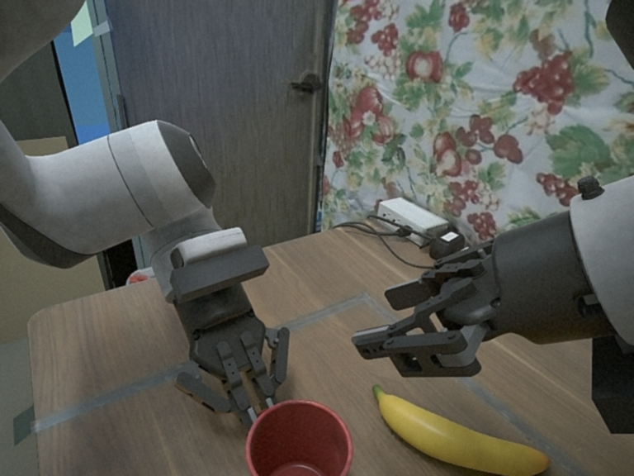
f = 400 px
Q1. Depth estimate for the yellow banana at (x=450, y=439), please. Report lengths in cm. No need to be exact.
A1. 41 cm

Q2. Depth estimate for pixel (x=44, y=217), please. Report lengths in cm. No need to be exact.
A2. 32 cm

Q3. Depth estimate for pixel (x=370, y=250), please. Report lengths in cm. No need to be exact.
A3. 79 cm

Q4. Depth estimate for the white box at (x=400, y=216), please. Report lengths in cm. No need to be exact.
A4. 84 cm

Q5. Depth estimate for pixel (x=347, y=360), please. Report lengths in cm. No need to be exact.
A5. 54 cm

Q6. Depth estimate for pixel (x=17, y=472), please. Report lengths in cm. No need to be exact.
A6. 122 cm

